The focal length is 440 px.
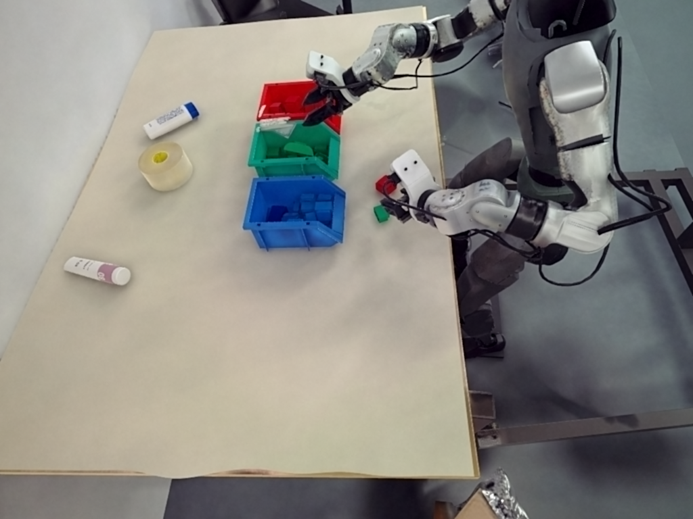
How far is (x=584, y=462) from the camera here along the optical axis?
4.158 feet

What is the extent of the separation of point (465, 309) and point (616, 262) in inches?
33.00

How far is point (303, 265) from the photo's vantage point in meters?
0.82

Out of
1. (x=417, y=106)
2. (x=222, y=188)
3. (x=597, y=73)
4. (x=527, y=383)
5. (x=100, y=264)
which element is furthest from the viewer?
(x=527, y=383)

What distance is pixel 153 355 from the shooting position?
754mm

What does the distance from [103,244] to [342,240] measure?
501 millimetres

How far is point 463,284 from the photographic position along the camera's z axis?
1060 millimetres

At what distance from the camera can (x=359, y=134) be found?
988 millimetres

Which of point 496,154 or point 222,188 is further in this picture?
point 496,154

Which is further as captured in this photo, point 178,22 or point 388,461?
point 178,22

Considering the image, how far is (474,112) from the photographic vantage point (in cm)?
208.8

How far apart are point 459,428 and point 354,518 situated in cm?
80.7

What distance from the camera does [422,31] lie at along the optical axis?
79.9 centimetres

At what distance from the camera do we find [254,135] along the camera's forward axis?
90.2cm

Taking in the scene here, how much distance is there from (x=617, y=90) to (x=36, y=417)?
3.274ft

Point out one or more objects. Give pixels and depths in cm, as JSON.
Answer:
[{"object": "tape roll", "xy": [169, 156], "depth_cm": 94.2}, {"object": "white bottle", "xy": [153, 126], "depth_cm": 103.5}, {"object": "blue bin", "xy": [263, 190], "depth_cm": 85.2}]

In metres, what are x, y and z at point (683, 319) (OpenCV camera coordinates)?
(1.121, 0.199, 1.456)

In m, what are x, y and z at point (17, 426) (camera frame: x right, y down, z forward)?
(-0.536, 0.273, 0.713)
